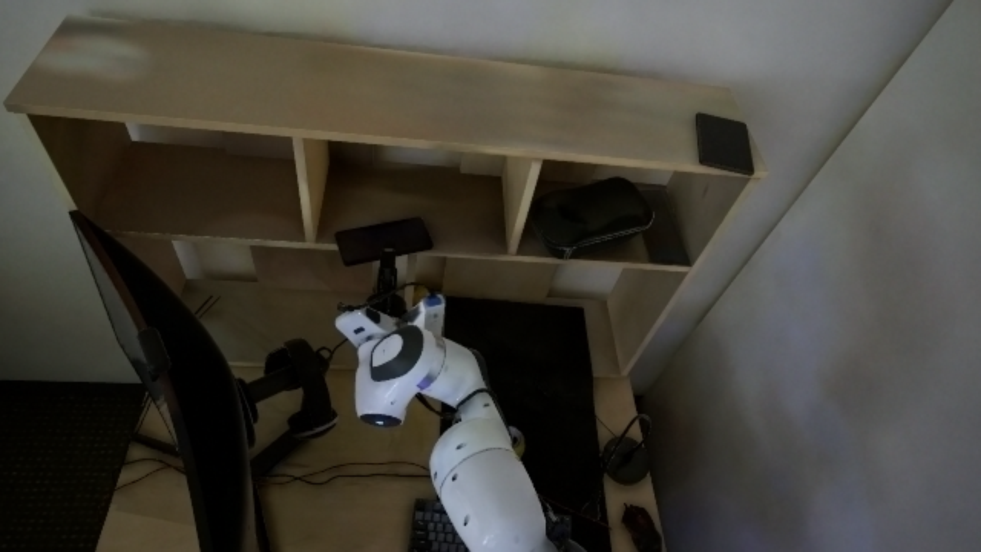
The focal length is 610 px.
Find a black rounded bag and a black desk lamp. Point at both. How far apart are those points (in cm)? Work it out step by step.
Black rounded bag: pixel (586, 230), depth ≈ 116.2 cm
Black desk lamp: pixel (638, 460), depth ≈ 150.4 cm
Gap across the image ≈ 57.5 cm
Depth gap = 150.4 - 116.2 = 34.2 cm
Straight-line distance = √(gap across the image² + depth gap²) = √(57.5² + 34.2²) = 66.9 cm
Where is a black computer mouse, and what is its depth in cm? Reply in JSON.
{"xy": [636, 514], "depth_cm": 141.0}
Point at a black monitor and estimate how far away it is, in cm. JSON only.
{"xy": [195, 405], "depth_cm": 89.5}
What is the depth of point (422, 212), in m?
1.265
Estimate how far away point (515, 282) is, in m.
1.689
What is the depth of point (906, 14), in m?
1.162
